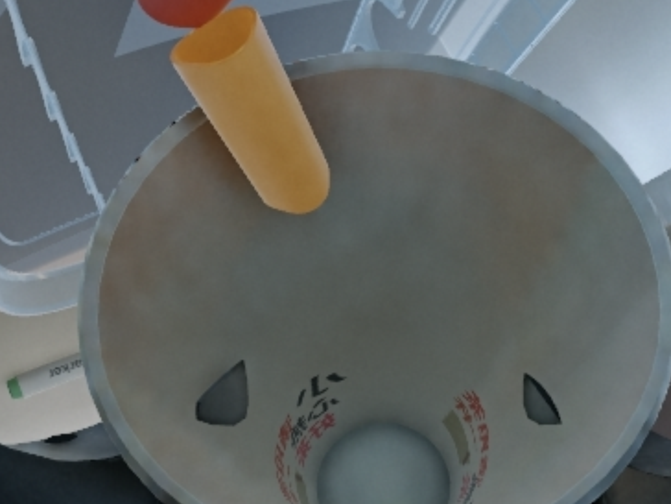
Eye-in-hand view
Which direction and how far sideways to align the fingertips with the white marker located at column 72, row 370?
15.9 centimeters to the left
camera to the white marker located at column 72, row 370 distance pls
25.8 centimeters
